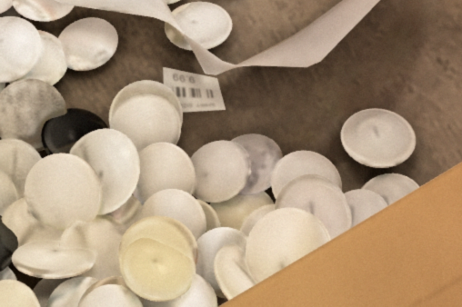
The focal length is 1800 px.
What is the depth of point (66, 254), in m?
1.01
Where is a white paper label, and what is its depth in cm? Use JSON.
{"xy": [202, 99], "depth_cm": 107.4}
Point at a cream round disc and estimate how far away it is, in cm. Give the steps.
Location: (169, 270)
Opposite edges: (121, 256), (190, 286)
Size in pixels = √((190 − 121)² + (286 − 256)²) = 75 px
True size ≈ 4.2 cm
Depth = focal length × true size / size in pixels = 1800 × 4.2 / 75 = 100.8 cm
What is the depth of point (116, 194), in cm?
102.7
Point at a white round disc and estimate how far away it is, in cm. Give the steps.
Location: (79, 50)
Opposite edges: (62, 51), (117, 35)
Size in pixels = √((117 − 62)² + (51 − 35)²) = 57 px
True size ≈ 3.4 cm
Depth = focal length × true size / size in pixels = 1800 × 3.4 / 57 = 107.4 cm
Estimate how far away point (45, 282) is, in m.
1.03
